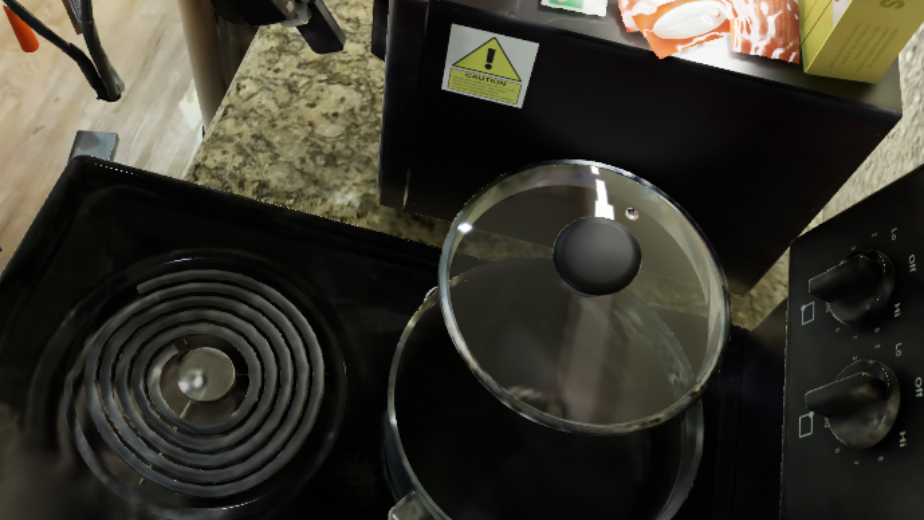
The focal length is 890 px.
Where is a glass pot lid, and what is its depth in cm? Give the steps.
Location: (535, 298)
Edges: (438, 297), (730, 297)
Size in the image = 730 - 438 = 292 px
Physical size: about 20.4 cm
Depth = focal length * physical size / size in the image = 890 * 20.4 / 292 = 62.2 cm
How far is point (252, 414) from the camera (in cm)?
64.2
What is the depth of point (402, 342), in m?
0.586
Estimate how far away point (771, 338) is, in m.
0.666
